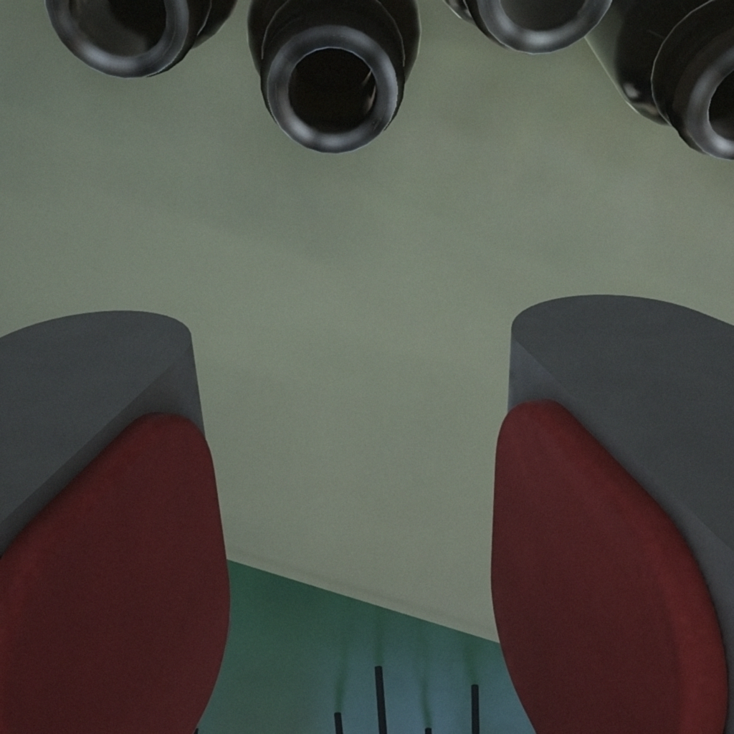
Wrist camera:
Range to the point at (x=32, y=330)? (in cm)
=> The depth is 7.6 centimeters.
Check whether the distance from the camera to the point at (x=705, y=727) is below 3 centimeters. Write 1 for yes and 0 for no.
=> 0
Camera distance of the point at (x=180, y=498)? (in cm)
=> The depth is 6.5 centimeters.
